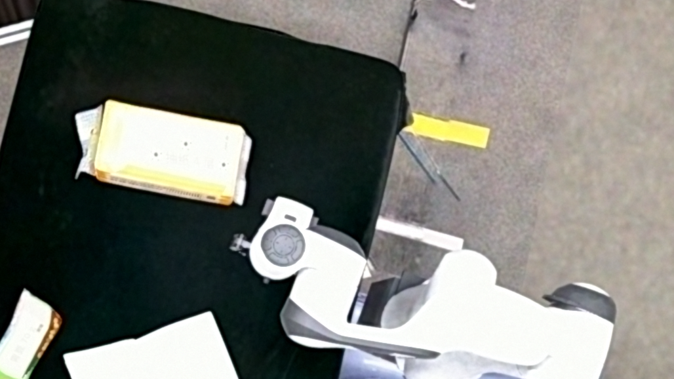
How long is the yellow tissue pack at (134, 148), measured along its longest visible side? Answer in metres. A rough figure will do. 0.3 m.
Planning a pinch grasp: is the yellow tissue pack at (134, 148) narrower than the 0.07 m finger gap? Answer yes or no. No.
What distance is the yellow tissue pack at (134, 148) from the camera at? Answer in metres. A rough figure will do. 3.4 m.
